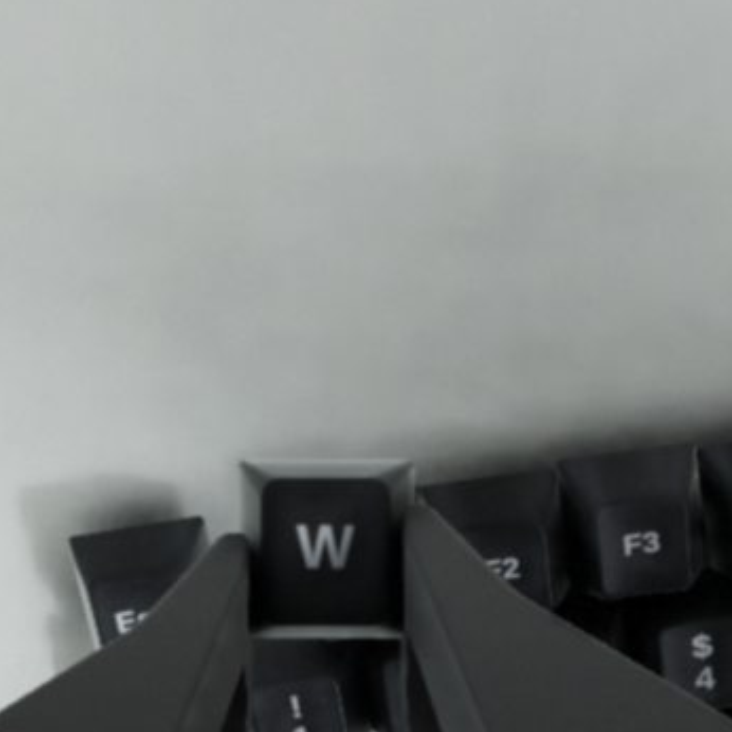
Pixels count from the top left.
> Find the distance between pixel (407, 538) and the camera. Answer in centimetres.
16.4 centimetres
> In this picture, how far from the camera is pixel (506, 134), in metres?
0.215 metres
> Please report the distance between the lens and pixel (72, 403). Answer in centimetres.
22.6 centimetres
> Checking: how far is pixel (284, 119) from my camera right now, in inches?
8.4 inches
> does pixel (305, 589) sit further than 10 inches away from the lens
no
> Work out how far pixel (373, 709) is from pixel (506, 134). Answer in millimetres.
79 millimetres
